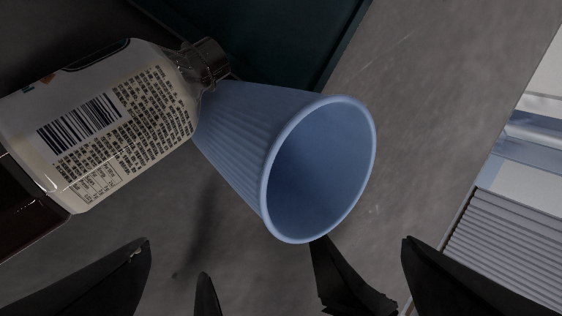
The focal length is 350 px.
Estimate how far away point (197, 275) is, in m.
0.30
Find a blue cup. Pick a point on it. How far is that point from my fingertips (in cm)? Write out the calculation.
Where the fingertips would meet: at (281, 258), depth ≈ 12.3 cm
Blue cup: at (258, 134), depth ≈ 17.0 cm
Forward = object depth − fingertip depth = 17.0 − 12.3 = 4.7 cm
Right of the fingertips ≈ -1.1 cm
Down from the fingertips ≈ -4.6 cm
Straight-line distance = √(forward² + right² + down²) = √(4.7² + (-1.1)² + (-4.6)²) = 6.7 cm
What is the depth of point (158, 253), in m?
0.27
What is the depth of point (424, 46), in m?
0.39
